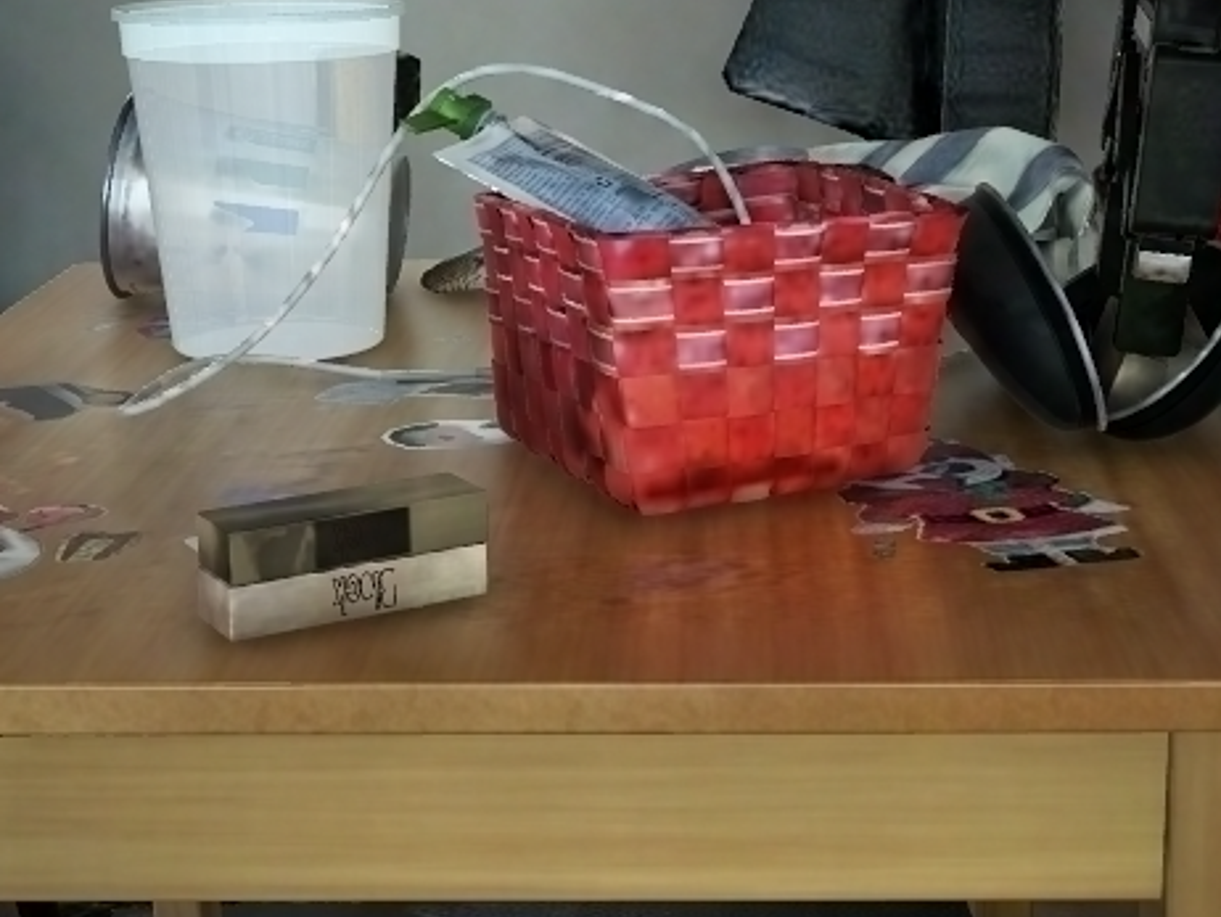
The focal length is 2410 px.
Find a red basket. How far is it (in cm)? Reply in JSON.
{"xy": [759, 355], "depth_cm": 74.1}
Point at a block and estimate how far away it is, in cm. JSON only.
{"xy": [373, 529], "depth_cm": 64.2}
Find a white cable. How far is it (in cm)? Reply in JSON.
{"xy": [239, 350], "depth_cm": 81.2}
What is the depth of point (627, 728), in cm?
60.1
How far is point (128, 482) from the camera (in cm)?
78.7
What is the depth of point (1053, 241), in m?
1.056
